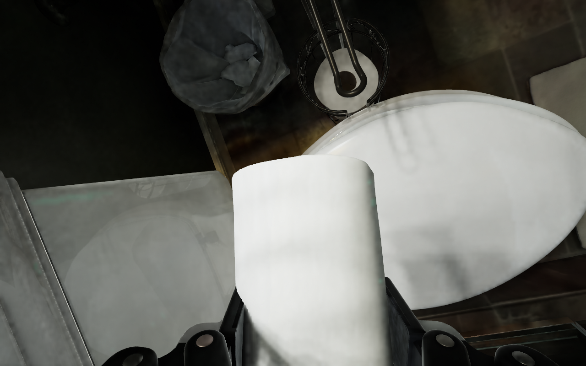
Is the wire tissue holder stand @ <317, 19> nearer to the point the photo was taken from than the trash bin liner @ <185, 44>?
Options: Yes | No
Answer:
Yes
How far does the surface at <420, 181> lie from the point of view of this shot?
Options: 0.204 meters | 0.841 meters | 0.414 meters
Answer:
0.414 meters
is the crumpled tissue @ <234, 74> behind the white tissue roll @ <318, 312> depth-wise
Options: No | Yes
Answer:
Yes
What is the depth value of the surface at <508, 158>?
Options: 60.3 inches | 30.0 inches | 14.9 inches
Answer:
14.9 inches
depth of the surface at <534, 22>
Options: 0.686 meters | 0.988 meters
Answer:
0.686 meters
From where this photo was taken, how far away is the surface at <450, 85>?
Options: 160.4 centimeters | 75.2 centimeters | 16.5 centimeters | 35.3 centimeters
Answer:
75.2 centimeters
